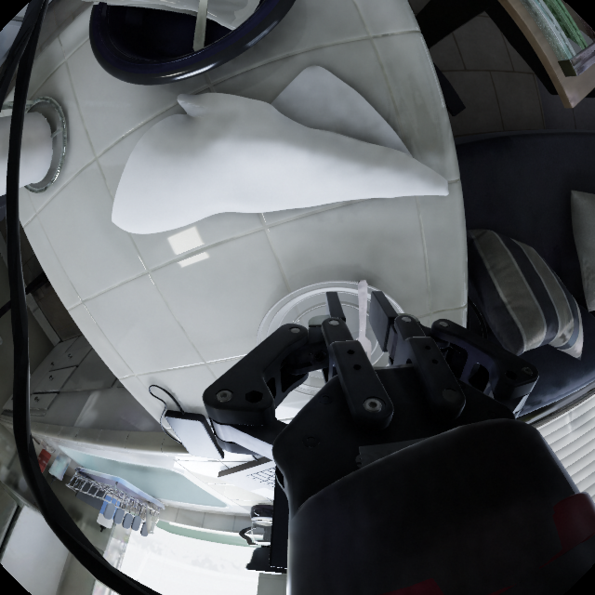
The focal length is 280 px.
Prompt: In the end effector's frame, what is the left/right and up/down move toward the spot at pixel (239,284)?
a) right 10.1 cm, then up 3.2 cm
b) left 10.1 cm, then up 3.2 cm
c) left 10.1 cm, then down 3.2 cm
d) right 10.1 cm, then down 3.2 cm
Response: c

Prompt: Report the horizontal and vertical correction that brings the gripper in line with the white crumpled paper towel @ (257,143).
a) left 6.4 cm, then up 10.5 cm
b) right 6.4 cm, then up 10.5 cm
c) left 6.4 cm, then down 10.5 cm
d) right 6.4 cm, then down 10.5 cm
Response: a

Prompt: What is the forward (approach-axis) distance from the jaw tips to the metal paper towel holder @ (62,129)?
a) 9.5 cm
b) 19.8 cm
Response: a

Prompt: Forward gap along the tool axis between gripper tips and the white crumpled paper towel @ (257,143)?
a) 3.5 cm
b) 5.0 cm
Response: b

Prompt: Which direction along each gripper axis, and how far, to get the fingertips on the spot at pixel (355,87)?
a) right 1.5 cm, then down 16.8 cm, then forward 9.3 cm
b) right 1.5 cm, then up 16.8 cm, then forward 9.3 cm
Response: b

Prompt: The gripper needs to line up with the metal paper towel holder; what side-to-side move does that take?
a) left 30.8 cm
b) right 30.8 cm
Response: a

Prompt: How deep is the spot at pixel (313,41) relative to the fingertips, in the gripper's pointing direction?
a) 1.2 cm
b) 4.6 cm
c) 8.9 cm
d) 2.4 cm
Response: c

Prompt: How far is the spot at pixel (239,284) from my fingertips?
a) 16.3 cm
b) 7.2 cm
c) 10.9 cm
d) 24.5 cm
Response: a

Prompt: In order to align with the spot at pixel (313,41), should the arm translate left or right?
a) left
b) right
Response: a

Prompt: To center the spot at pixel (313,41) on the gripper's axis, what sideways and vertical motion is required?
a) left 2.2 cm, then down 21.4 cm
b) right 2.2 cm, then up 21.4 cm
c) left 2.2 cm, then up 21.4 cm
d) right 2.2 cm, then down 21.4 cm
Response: c

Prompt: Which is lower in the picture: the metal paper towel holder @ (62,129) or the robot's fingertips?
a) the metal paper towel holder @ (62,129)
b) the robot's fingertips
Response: b

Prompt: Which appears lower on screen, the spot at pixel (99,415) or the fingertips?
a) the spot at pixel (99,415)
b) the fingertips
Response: a

